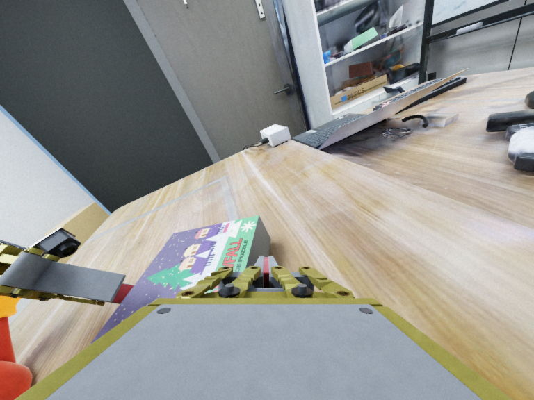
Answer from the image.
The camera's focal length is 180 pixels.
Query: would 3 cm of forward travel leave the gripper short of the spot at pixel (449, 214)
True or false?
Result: false
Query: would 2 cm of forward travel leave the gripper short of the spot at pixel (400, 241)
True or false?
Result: false
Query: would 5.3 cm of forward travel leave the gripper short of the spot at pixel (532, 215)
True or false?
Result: false
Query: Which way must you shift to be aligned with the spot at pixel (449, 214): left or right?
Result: right
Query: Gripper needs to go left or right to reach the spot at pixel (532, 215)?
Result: right
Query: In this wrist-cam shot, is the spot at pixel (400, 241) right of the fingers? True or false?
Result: true
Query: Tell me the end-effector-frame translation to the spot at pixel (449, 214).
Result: 20.7 cm right / 5.5 cm up / 1.2 cm forward
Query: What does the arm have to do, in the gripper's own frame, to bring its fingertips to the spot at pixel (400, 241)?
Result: 14.8 cm right / 2.6 cm up / 1.0 cm forward
